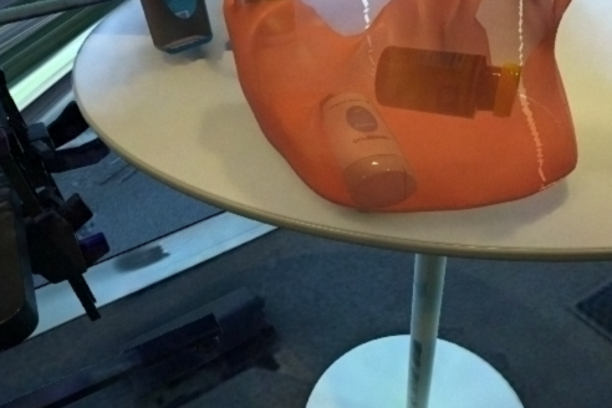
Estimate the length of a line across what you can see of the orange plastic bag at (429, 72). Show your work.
True span ≈ 20.4 cm
Endpoints: (237, 72), (559, 72)
Span in the image = 559 - 237 = 322 px
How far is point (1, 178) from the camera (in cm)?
50.2
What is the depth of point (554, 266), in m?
1.74
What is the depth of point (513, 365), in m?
1.45
